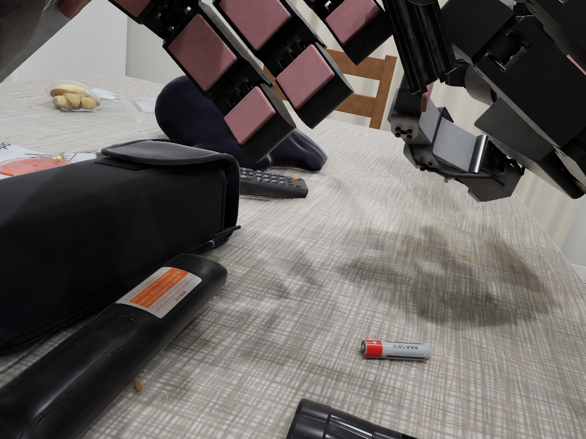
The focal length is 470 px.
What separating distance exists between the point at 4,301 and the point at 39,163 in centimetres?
27.9

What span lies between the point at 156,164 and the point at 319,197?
0.26m

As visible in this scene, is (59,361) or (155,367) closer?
(59,361)

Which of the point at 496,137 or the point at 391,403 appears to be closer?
the point at 391,403

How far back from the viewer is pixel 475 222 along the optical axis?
23.03 inches

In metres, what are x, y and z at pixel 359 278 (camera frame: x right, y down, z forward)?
(0.055, 0.049, 0.396)

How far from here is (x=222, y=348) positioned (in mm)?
282

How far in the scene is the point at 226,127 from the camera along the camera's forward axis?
588 millimetres

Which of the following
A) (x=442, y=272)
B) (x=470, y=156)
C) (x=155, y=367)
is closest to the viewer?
(x=155, y=367)

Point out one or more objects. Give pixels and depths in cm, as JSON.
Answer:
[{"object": "black flashlight battery cover", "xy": [434, 52], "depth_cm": 19.9}, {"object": "long black bar", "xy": [65, 364], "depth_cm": 21.8}]

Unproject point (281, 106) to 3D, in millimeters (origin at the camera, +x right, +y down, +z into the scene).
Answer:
(-6, -55, 233)

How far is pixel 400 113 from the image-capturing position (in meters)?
0.33

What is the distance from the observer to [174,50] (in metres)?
0.24

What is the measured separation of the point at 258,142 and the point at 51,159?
0.35m

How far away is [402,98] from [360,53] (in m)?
0.08

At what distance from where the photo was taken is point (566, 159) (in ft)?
0.78

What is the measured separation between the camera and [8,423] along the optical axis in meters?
0.19

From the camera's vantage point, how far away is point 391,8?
0.725 ft
